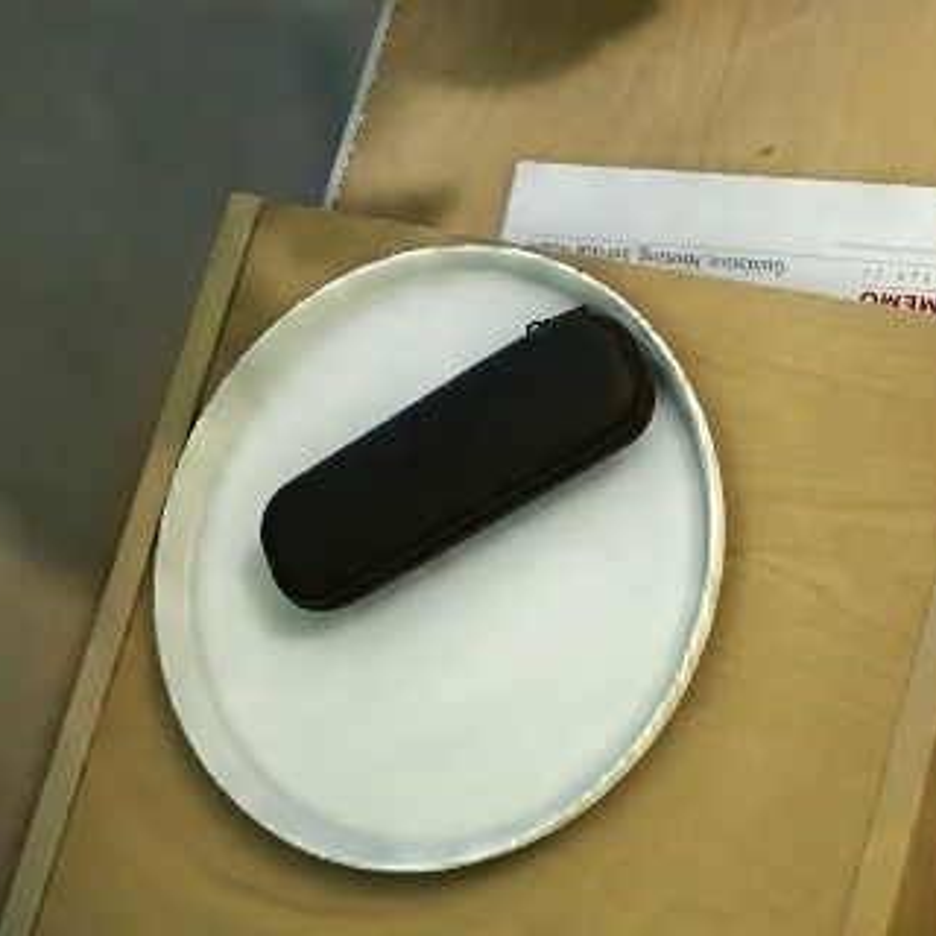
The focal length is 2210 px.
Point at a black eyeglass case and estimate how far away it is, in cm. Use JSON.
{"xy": [472, 454], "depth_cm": 88.9}
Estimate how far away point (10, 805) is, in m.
1.120
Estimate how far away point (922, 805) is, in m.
0.833
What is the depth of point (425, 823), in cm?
90.0
